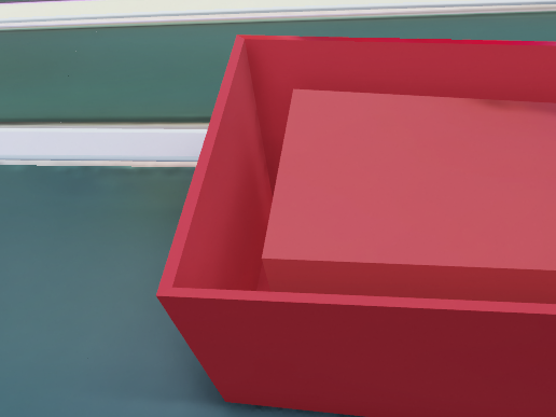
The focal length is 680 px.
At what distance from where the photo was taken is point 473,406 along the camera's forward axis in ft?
0.715

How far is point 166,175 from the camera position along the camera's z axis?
335 millimetres

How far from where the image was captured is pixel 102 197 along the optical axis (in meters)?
0.323

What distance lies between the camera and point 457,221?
0.220 metres

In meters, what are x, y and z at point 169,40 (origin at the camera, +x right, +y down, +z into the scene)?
(-0.072, -0.109, 0.447)

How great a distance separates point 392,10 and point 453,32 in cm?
4.7

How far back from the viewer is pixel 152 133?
0.363 m

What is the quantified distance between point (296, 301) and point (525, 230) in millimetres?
76

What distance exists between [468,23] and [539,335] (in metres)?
0.295

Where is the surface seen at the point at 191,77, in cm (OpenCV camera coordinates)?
(-5.3, -7.8, 41.0)

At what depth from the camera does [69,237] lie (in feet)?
0.990

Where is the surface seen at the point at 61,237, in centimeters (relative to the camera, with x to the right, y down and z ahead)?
(-9.9, 1.3, 30.2)

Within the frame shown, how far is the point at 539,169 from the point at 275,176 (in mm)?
111

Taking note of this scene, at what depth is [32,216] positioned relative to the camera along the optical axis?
1.030ft

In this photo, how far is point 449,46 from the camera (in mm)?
289

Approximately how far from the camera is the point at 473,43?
0.288 meters
